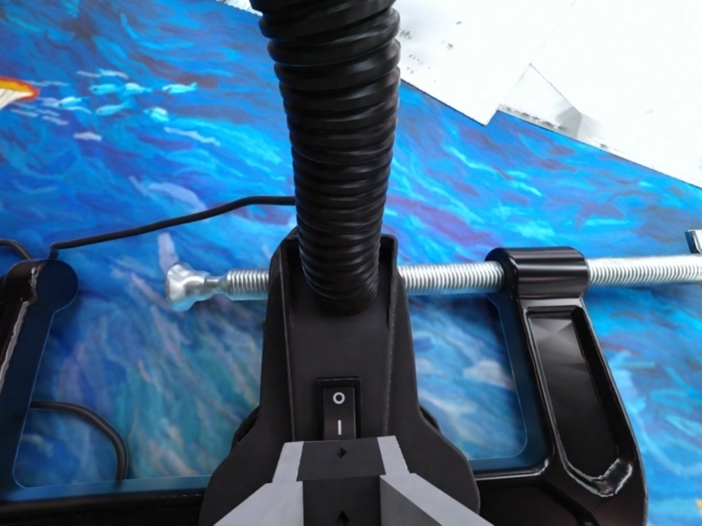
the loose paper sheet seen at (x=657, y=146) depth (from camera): 8in
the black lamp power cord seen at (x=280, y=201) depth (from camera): 4in
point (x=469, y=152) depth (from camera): 8in
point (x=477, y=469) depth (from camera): 5in
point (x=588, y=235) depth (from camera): 7in
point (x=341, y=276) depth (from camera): 3in
